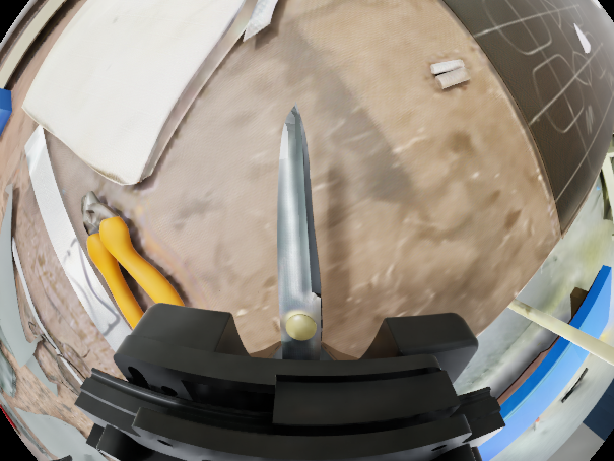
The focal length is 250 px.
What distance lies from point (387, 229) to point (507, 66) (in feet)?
0.81

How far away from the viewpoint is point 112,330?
0.18m

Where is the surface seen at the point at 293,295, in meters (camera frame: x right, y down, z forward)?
(-0.007, 0.035, 0.129)

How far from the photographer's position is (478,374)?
1220 mm

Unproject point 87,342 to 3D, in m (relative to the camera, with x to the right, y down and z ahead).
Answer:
(-0.256, 0.132, 0.191)

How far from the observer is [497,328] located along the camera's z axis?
3.872ft

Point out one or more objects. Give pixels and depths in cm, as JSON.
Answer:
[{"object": "scissors", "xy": [292, 203], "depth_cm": 12.4}, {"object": "orange pliers", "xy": [114, 248], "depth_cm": 15.9}, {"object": "metal ruler", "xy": [61, 229], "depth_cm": 16.9}, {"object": "dark sheet", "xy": [568, 130], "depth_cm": 18.1}]

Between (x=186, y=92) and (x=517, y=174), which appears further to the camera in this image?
(x=517, y=174)

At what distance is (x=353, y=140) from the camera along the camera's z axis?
180 millimetres

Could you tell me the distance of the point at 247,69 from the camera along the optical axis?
0.17 meters

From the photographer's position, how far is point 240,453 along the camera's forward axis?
0.070 ft

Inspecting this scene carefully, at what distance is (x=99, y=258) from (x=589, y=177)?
0.60m

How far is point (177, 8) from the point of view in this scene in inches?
5.36

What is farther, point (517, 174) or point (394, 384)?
point (517, 174)

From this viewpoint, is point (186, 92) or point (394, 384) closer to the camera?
point (394, 384)

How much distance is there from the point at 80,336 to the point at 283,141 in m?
0.32

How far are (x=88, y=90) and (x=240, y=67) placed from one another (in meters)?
0.15

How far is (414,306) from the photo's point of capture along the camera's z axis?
0.20 meters
